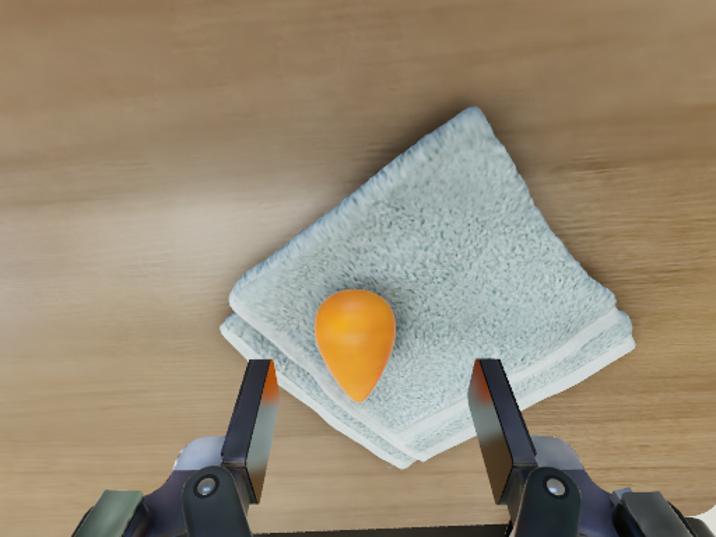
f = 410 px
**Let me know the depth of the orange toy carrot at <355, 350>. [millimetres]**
200

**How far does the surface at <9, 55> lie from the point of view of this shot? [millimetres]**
186

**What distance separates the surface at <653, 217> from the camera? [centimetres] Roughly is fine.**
22

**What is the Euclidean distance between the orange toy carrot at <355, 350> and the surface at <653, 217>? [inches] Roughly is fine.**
7

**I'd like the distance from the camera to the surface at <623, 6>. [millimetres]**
175

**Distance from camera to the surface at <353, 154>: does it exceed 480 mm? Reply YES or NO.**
NO

